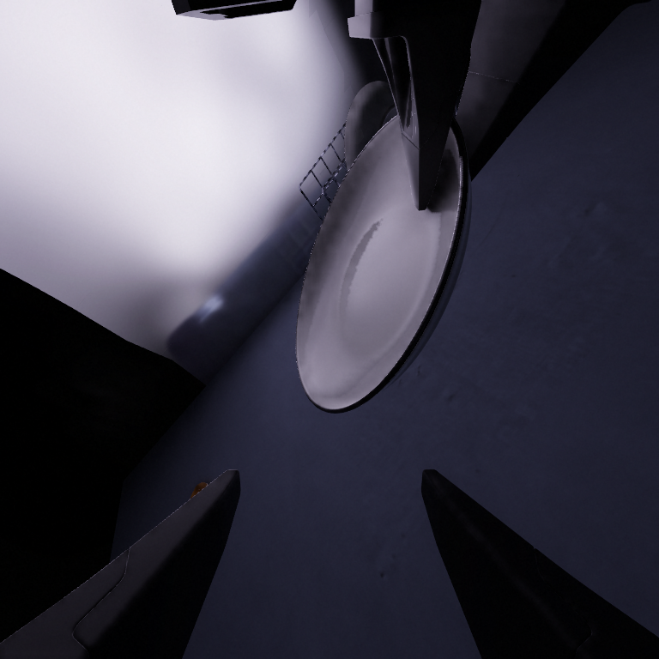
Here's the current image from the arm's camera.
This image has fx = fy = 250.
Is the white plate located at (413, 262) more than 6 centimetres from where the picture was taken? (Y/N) Y
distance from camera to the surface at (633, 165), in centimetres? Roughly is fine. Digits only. 25
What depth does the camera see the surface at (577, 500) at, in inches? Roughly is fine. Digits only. 6
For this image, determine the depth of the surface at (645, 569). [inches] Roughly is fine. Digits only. 5
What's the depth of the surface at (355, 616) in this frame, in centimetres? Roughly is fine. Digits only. 20
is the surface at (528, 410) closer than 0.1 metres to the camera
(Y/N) N
